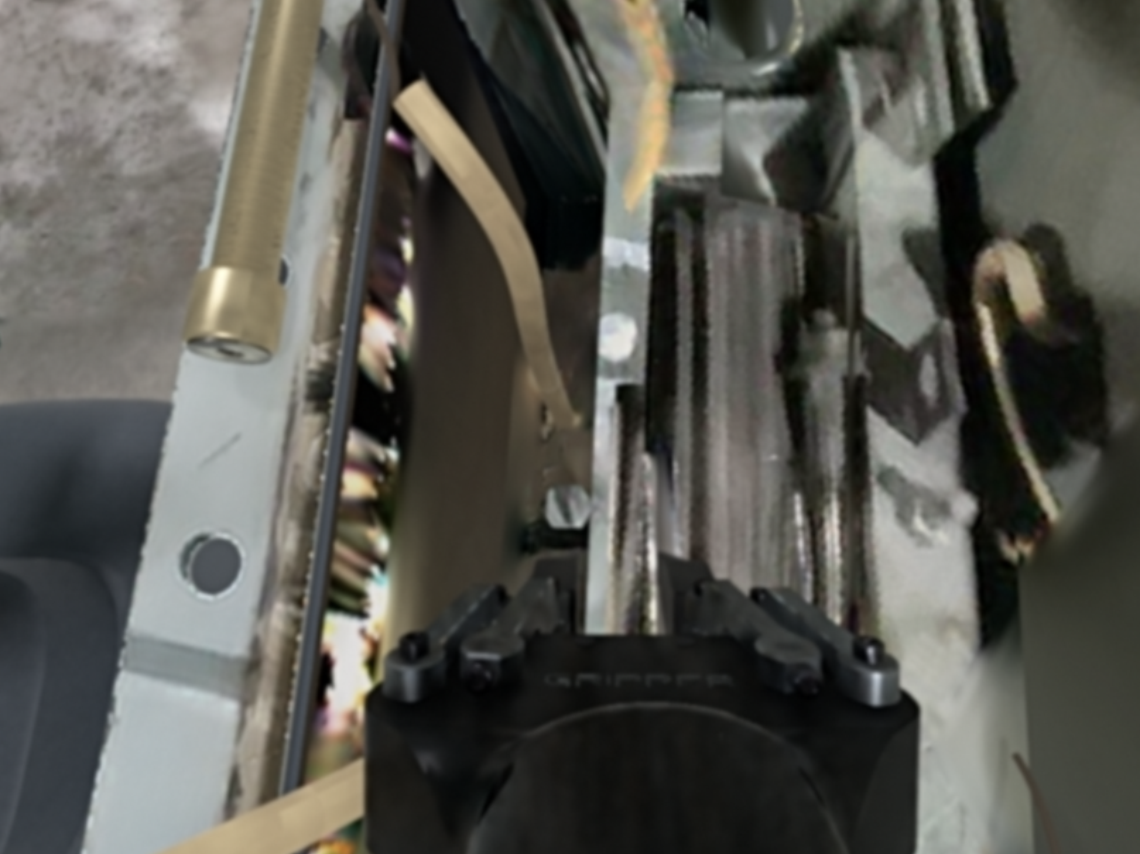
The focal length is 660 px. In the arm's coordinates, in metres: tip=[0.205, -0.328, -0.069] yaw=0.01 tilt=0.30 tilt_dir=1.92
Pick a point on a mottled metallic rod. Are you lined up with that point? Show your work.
Mottled metallic rod: pixel (623, 585)
Spot straight below the gripper: (619, 556)
Offset right in the picture ~ 0.002 m
Offset up in the picture ~ -0.010 m
Picture right, in the arm's axes = (cos(yaw), sin(yaw)) = (cos(0.01), sin(0.01)) = (1.000, 0.010)
Picture up, in the arm's axes = (-sin(yaw), cos(yaw)) = (-0.010, 1.000)
Move = offset right * picture right + offset up * picture up = 0.002 * (1.000, 0.010) + (-0.010) * (-0.010, 1.000) = (0.002, -0.010) m
Target = tip + move = (0.205, -0.328) + (0.002, -0.010) = (0.207, -0.338) m
Length of the move = sqrt(0.002**2 + (-0.010)**2) = 0.010 m
Lined up (within 0.02 m)? 0.010 < 0.02, so yes
